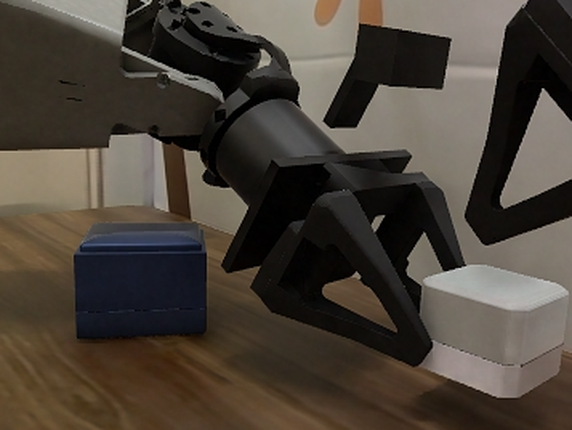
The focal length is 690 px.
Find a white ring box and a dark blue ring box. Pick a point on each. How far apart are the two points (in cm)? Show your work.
White ring box: pixel (495, 337), depth ~ 27.1 cm
Dark blue ring box: pixel (170, 297), depth ~ 37.3 cm
Difference in the image plane ~ 15.9 cm
Depth difference = 37.3 - 27.1 = 10.2 cm
Total distance = sqrt(difference in the image plane**2 + depth difference**2) = sqrt(15.9**2 + 10.2**2) = 18.9 cm
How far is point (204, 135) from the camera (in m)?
0.360
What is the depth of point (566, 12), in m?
0.197
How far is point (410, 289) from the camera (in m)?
0.361
